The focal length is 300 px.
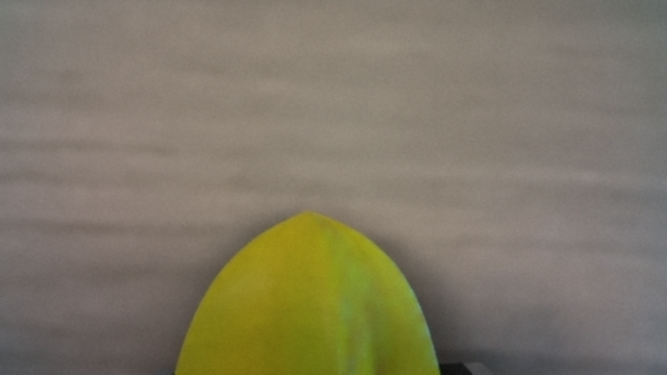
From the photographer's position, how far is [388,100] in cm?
10.0

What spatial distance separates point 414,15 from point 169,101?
0.087 meters

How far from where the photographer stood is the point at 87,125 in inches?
3.86

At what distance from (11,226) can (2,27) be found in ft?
0.217

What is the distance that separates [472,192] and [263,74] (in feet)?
0.261

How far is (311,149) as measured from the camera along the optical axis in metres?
0.099

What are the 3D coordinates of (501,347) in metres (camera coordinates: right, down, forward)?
(0.053, 0.051, 0.095)

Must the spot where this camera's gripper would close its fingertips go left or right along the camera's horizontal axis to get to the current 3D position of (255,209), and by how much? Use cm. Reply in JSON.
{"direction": "left", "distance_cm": 2.2}

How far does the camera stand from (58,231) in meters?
0.096

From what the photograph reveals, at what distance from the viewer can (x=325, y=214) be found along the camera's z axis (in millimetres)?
97

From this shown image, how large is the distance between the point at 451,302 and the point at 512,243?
1.09 inches

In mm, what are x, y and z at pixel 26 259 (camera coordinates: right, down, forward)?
(-97, 23, 95)

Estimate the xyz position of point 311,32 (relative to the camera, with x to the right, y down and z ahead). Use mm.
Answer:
(-8, -52, 102)

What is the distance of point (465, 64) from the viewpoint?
0.334ft

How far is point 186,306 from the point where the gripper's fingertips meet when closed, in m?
0.049

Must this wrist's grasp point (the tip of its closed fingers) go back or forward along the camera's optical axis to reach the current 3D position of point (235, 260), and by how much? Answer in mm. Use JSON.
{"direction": "back", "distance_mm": 20}

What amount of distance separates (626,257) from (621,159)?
0.032 meters

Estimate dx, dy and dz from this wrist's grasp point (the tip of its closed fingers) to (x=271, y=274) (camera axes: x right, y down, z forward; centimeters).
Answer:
(-0.9, -3.8, -2.3)

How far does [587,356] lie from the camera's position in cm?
9.6

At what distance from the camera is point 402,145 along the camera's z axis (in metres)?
0.099

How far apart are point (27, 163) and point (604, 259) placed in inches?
7.46

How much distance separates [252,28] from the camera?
0.333ft
